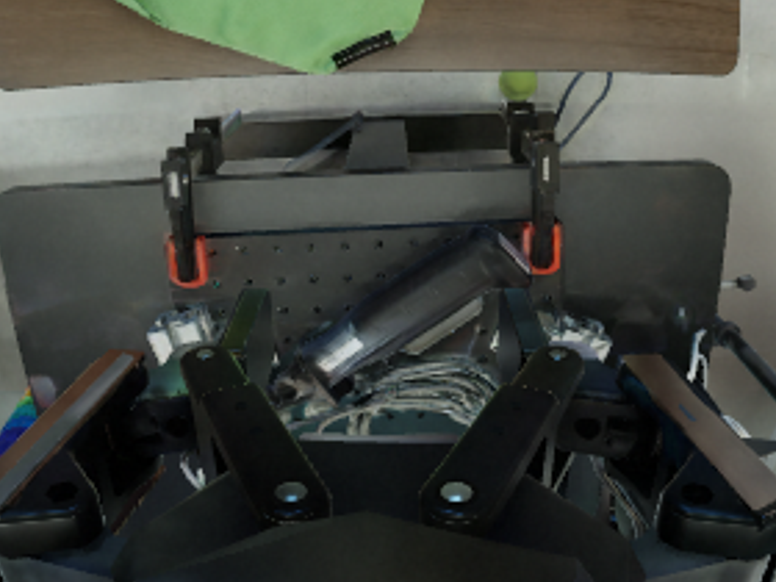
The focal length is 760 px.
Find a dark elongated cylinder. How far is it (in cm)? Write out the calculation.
Location: (442, 278)
Endpoints: (373, 291), (413, 354)
Apparent span = sqrt((413 - 373)^2 + (354 - 291)^2) = 75 px
Real span: about 5.5 cm
Distance from the camera = focal length * real span / apparent span = 760 * 5.5 / 75 = 55.7 cm
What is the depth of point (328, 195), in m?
0.566
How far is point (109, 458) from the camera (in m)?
0.158
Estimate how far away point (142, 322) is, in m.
0.597
